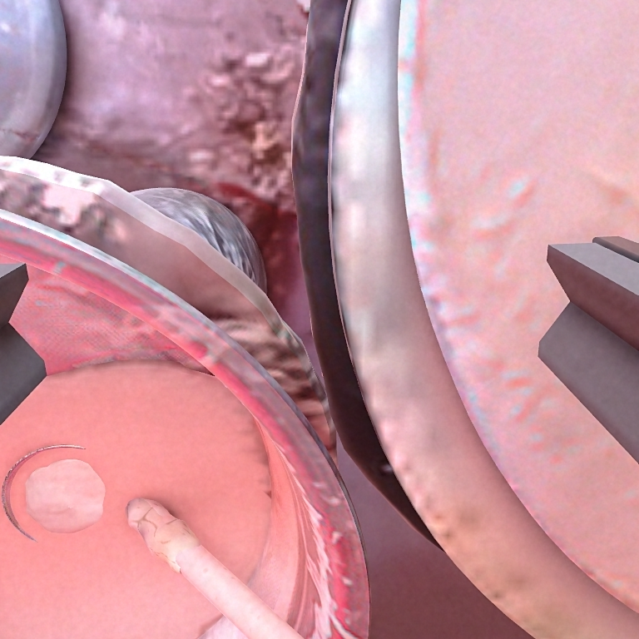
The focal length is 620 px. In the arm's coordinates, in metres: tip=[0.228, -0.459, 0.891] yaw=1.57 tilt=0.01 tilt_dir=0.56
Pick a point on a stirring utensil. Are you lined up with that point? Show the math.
Stirring utensil: pixel (194, 558)
Where the gripper would land: (295, 120)
Gap right in the image ≈ -0.082 m
Gap up in the image ≈ -0.269 m
Image right, in the arm's axes = (cos(yaw), sin(yaw)) = (cos(1.57), sin(1.57)) = (0.001, 1.000)
Image up, in the arm's axes = (-sin(yaw), cos(yaw)) = (-1.000, 0.001)
Move = gap right × image right + gap up × image up = -0.082 × (0.001, 1.000) + (-0.269) × (-1.000, 0.001) = (0.269, -0.082) m
Target = tip + move = (0.228, -0.459) + (0.269, -0.082) = (0.497, -0.541) m
Length of the move = √(0.269² + (-0.082)²) = 0.281 m
Lined up (within 0.02 m)? 0.281 ≥ 0.02, so no
